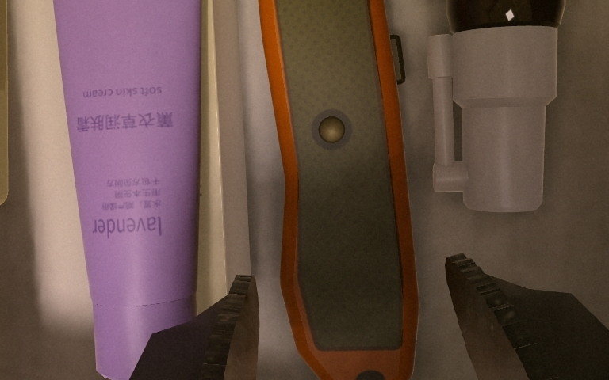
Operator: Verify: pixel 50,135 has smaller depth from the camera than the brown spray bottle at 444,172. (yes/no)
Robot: no
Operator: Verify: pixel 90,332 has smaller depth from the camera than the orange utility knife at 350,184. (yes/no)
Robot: no
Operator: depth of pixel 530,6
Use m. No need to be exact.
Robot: ~0.14 meters
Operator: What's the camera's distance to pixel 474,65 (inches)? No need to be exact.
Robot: ~6 inches
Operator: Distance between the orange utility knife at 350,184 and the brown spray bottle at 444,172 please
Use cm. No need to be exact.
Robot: ~2 centimeters
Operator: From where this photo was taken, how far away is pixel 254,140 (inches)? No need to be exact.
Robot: ~7 inches
